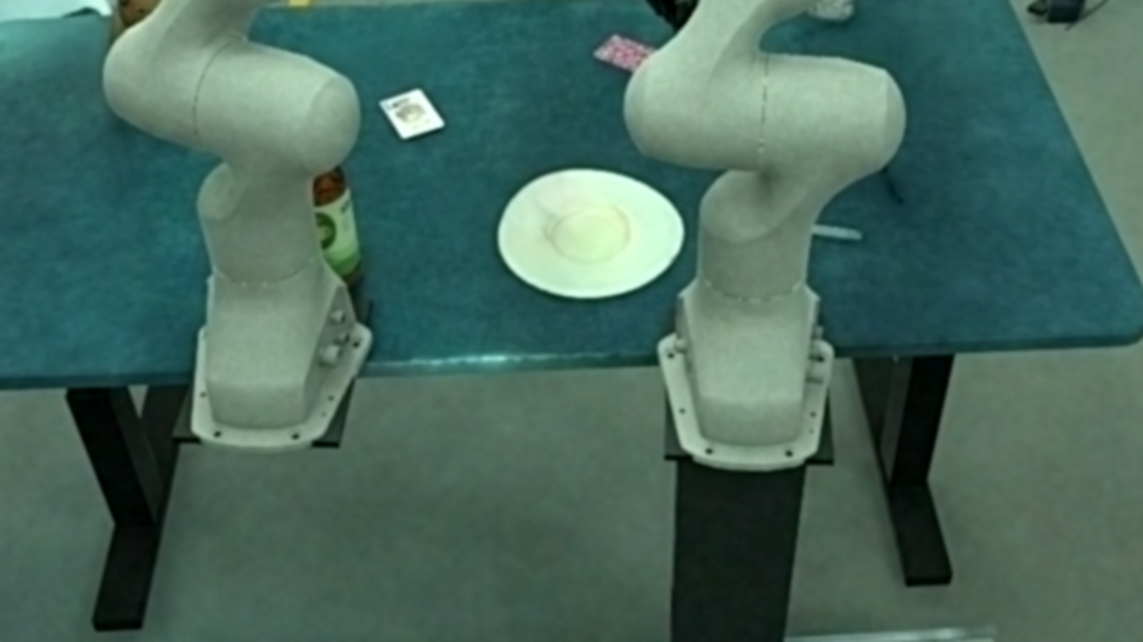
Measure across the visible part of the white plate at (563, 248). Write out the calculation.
Actual size: about 21.3 cm
Edges: (499, 233), (682, 233)
Apparent size = 682 - 499 = 183 px
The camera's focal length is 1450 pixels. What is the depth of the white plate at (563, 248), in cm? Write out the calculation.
Distance from the camera = focal length * actual size / apparent size = 1450 * 21.3 / 183 = 168.8 cm
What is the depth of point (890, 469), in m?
2.26
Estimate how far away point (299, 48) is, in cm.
199.4
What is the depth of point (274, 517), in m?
2.28
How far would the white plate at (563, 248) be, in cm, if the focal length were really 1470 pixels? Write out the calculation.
Distance from the camera = focal length * actual size / apparent size = 1470 * 21.3 / 183 = 171.1 cm
